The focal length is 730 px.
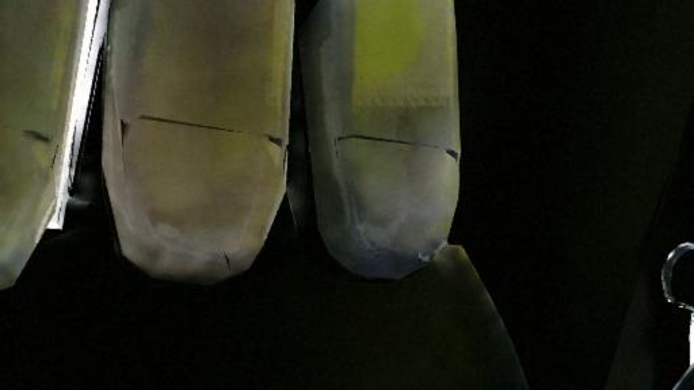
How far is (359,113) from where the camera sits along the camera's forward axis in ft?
0.230

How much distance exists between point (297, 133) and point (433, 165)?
0.61 inches

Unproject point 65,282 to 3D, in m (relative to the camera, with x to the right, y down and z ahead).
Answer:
(-0.034, 0.010, 0.087)

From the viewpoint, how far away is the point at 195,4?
6.3 cm

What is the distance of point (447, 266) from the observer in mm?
117

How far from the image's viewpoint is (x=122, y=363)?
81mm

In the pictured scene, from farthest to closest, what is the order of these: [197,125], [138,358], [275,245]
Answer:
[275,245] > [138,358] > [197,125]

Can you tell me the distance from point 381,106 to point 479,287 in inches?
2.16

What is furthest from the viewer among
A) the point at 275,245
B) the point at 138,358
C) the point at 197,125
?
the point at 275,245

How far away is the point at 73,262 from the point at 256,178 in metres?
0.040

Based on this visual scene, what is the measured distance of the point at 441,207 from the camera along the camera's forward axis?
7.1 cm

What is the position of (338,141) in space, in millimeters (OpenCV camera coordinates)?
(-1, -5, 70)

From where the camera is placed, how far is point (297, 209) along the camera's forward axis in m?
0.078

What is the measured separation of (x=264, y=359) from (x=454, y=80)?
41 millimetres

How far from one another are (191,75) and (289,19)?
12 millimetres

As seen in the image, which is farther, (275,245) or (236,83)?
(275,245)

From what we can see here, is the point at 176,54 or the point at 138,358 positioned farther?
the point at 138,358

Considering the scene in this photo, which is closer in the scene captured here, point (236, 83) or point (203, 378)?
point (236, 83)

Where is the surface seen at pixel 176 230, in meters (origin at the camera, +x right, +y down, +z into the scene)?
(-0.014, 0.003, 0.058)

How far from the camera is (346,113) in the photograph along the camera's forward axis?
70mm

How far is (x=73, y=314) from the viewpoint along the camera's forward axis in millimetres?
84

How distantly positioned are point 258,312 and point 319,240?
2.5 centimetres

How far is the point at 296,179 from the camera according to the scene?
0.255ft
